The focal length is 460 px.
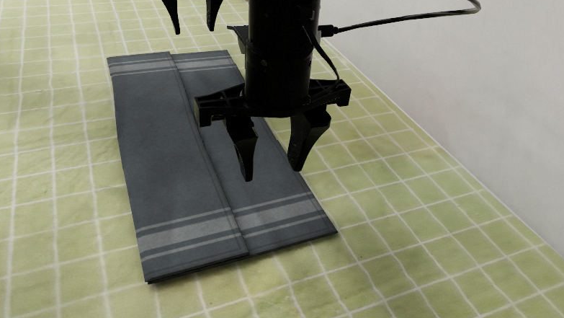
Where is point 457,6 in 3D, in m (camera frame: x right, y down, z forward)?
(0.220, -0.191, 0.568)

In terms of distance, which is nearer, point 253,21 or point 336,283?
point 253,21

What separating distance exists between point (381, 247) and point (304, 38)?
0.246 metres

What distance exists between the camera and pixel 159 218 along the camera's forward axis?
49.2cm

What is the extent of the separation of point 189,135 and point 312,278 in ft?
0.845

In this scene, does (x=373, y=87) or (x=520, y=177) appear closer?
(x=520, y=177)

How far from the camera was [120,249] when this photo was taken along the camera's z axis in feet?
1.545

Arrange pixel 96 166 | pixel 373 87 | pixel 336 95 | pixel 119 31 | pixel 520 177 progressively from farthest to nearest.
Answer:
pixel 119 31 → pixel 373 87 → pixel 96 166 → pixel 520 177 → pixel 336 95

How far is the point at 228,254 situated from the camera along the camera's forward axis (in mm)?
459

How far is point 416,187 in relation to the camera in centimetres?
57.3

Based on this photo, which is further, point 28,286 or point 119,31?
point 119,31

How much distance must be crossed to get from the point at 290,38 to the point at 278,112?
6.7 centimetres

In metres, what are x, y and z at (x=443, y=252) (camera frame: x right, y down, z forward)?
(0.173, 0.100, 0.492)

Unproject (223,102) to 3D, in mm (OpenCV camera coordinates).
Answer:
(-50, -49, 402)

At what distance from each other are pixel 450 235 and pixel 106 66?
1.894 feet

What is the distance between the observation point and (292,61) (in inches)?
14.56

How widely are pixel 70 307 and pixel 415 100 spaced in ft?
1.686

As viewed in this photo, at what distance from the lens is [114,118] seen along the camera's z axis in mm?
644

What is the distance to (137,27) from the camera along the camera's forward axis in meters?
0.878

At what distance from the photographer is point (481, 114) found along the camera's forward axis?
56.6 centimetres

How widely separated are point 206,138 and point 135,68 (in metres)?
0.213

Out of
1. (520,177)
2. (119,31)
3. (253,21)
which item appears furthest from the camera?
(119,31)

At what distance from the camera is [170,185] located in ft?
1.744
